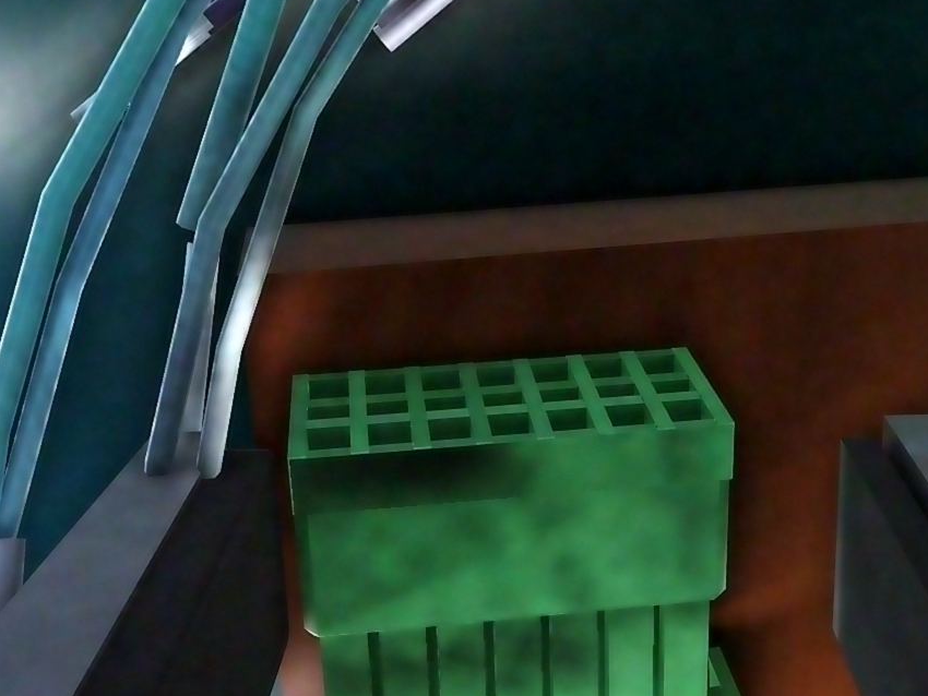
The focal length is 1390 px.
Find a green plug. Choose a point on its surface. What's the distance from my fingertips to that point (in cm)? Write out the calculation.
Where the fingertips would meet: pixel (556, 536), depth ≈ 8.1 cm
Green plug: pixel (451, 571), depth ≈ 8.1 cm
Forward = object depth − fingertip depth = 8.1 − 8.1 = 0.0 cm
Right of the fingertips ≈ -0.6 cm
Down from the fingertips ≈ 0.2 cm
Total distance = √(forward² + right² + down²) = √(0.0² + (-0.6)² + 0.2²) = 0.6 cm
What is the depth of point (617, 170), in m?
0.104
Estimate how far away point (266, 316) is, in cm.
8.8
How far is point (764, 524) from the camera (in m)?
0.098
